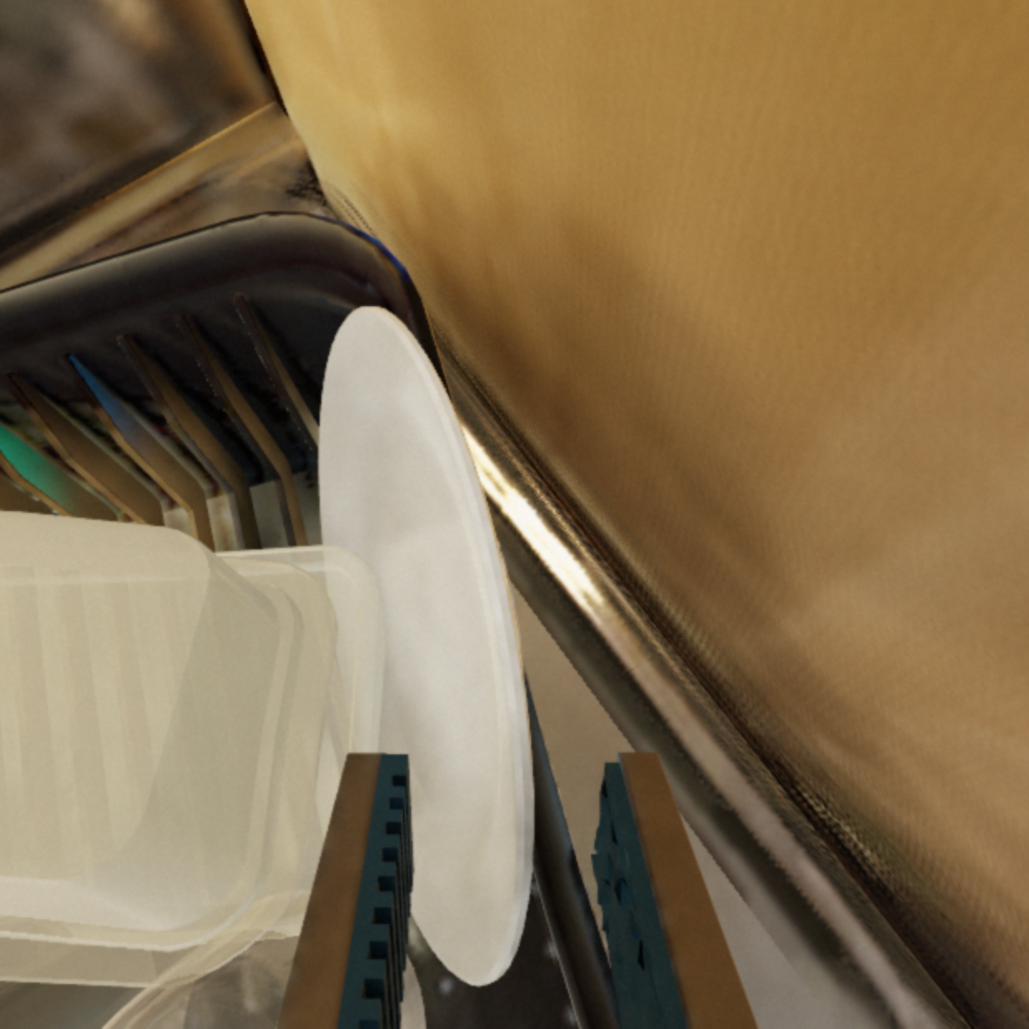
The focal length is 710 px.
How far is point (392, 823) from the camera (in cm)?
9.3
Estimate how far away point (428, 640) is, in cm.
16.7
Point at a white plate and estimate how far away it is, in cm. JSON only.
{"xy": [463, 823], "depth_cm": 15.7}
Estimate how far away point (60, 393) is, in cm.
20.4
